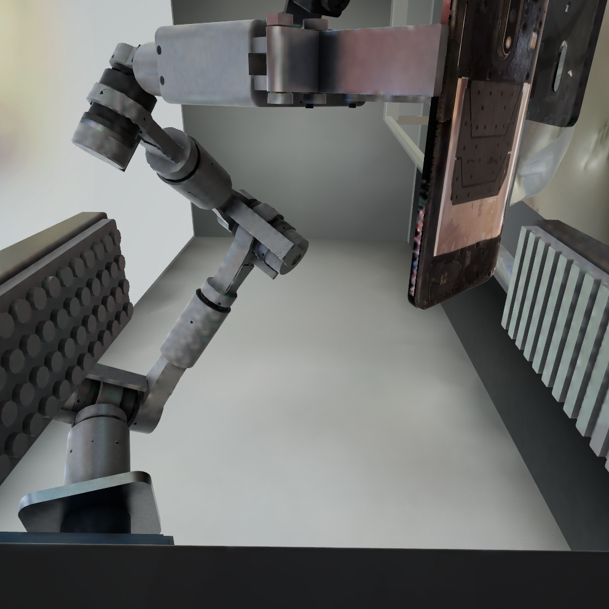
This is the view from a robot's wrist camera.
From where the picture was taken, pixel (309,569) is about 26 millimeters away.
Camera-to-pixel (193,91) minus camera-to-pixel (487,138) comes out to 74 millimeters.
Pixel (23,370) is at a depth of 65 millimeters.
